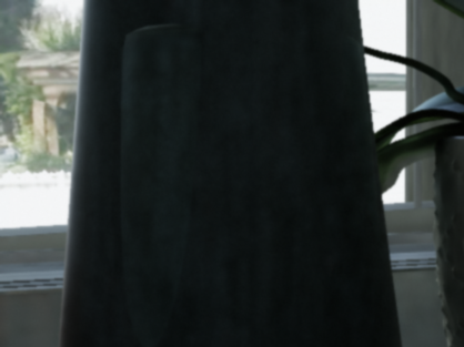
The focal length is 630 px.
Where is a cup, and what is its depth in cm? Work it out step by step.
Location: (151, 94)
Edges: (153, 346), (162, 24)
Size in pixels = √((162 − 153)² + (346 − 24)²) = 322 px
Actual size ≈ 5.7 cm
Distance from the camera = focal length × actual size / size in pixels = 630 × 5.7 / 322 = 11.2 cm
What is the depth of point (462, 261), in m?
0.166
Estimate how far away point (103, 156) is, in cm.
11.9
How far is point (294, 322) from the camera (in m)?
0.112
